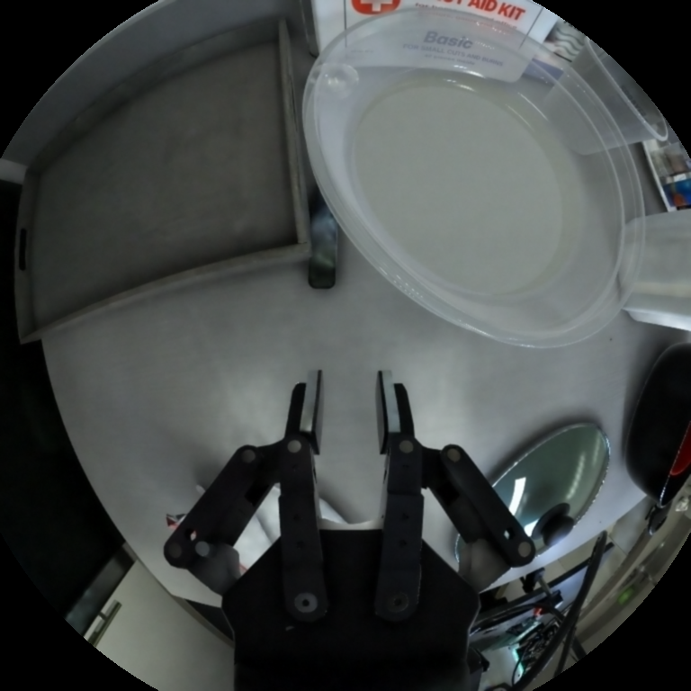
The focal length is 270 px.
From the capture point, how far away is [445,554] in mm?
248

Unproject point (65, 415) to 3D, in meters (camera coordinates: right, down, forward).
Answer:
(-0.387, 0.096, 0.220)

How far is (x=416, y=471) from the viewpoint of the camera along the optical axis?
0.09m

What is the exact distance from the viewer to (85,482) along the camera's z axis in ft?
0.89

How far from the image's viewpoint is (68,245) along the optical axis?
17.7 centimetres

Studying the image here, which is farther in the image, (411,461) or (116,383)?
(116,383)

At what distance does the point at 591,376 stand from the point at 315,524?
0.31 meters

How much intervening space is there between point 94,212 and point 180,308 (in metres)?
0.17

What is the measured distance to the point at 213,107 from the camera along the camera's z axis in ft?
0.52

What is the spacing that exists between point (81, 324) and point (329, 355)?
0.28 m

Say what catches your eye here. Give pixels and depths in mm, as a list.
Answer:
- gray tray (191, 140): 164 mm
- clear plastic bowl (556, 253): 167 mm

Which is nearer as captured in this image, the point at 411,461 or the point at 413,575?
the point at 413,575

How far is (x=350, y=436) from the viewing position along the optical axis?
21.6cm

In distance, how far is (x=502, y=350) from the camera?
0.20 m

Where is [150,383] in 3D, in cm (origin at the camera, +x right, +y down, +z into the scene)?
(-18.5, 3.6, 20.9)

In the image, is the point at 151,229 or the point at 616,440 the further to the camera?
the point at 616,440

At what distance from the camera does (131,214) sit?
0.575 ft

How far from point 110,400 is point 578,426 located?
0.51m
